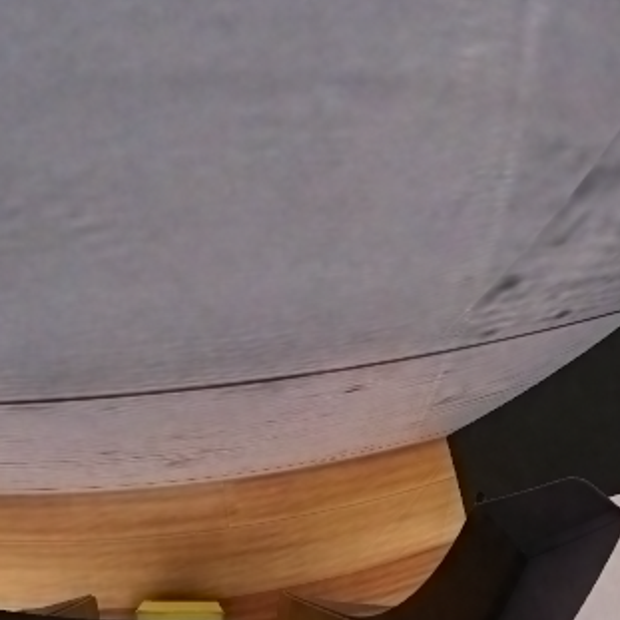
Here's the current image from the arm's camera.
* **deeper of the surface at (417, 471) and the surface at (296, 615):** the surface at (417, 471)
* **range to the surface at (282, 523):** 17.6 cm
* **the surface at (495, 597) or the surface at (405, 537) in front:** the surface at (495, 597)
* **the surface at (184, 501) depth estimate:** 17.0 cm
